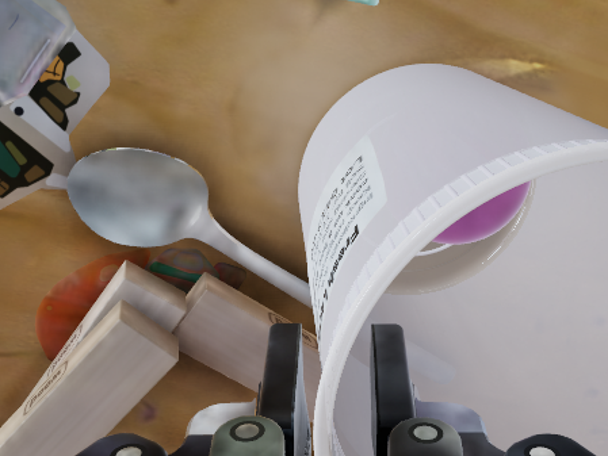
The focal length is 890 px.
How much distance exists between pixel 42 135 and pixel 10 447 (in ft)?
0.333

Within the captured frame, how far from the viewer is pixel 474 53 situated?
297mm

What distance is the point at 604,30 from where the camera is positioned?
0.300 meters

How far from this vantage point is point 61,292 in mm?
309

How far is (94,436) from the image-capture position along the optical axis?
0.983 feet

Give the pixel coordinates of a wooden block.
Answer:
(110,379)

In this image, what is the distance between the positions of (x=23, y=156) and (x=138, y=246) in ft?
0.158

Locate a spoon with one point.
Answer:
[167,210]

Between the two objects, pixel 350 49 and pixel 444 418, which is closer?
pixel 444 418

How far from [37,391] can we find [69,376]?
20mm

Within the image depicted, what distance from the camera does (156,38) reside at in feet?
0.920

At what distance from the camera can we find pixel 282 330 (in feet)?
0.611

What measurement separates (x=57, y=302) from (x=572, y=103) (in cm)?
19.2

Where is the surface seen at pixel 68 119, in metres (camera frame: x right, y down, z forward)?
(-0.075, -0.035, 0.286)

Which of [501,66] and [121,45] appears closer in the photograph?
[121,45]

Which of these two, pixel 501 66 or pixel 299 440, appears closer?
pixel 299 440

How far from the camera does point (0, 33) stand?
0.273 meters

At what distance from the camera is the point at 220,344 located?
0.310 meters

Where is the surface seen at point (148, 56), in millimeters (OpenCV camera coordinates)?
(-49, -54, 282)
